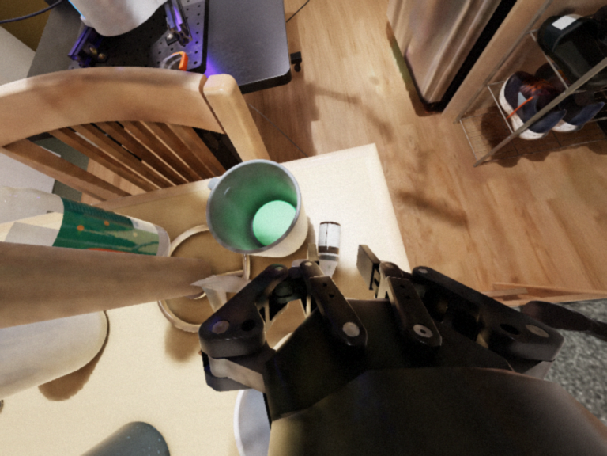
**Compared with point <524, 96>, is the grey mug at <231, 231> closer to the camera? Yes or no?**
yes

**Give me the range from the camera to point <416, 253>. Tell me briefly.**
In camera coordinates, point <416, 253> has a depth of 934 millimetres.

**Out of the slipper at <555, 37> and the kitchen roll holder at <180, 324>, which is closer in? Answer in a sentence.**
Between the kitchen roll holder at <180, 324> and the slipper at <555, 37>, the nearer to the camera turns out to be the kitchen roll holder.

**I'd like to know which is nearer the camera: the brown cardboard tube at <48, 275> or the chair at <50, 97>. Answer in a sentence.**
Out of the brown cardboard tube at <48, 275> and the chair at <50, 97>, closest to the camera is the brown cardboard tube.

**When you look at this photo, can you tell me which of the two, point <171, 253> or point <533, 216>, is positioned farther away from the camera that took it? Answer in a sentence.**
Of point <171, 253> and point <533, 216>, the more remote from the camera is point <533, 216>.

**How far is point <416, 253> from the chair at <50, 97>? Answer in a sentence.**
The Euclidean distance from point <416, 253> to the chair at <50, 97> measures 1169 millimetres.

